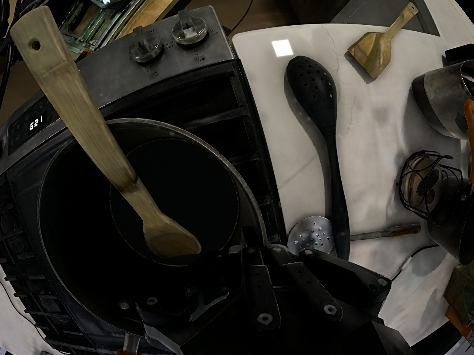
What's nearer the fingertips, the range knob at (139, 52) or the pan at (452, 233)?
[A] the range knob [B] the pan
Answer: [A]
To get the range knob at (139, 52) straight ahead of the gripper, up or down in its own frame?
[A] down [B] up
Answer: [B]
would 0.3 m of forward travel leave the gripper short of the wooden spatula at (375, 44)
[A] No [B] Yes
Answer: [A]
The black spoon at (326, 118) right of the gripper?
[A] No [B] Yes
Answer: [B]
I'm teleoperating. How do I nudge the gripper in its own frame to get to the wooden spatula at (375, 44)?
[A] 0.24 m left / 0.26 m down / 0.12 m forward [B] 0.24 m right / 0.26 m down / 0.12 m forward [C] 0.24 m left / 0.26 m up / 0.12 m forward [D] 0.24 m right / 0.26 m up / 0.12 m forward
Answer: [D]
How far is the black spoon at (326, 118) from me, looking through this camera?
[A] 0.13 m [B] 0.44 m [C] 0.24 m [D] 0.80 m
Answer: [C]
